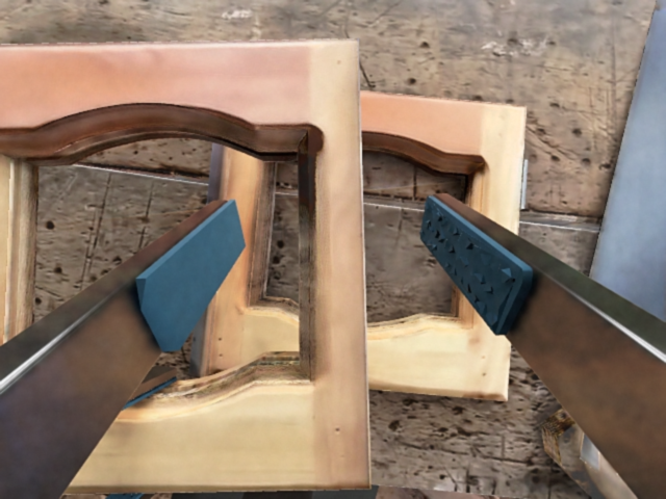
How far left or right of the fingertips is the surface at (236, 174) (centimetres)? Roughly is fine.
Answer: left: 9 cm
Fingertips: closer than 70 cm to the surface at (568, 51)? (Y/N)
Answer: Y
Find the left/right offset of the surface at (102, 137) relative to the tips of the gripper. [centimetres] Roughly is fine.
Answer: left: 16 cm
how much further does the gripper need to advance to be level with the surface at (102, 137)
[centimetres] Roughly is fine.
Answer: about 11 cm
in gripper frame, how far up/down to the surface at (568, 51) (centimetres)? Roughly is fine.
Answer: up: 10 cm
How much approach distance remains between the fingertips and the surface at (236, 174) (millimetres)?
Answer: about 157 mm
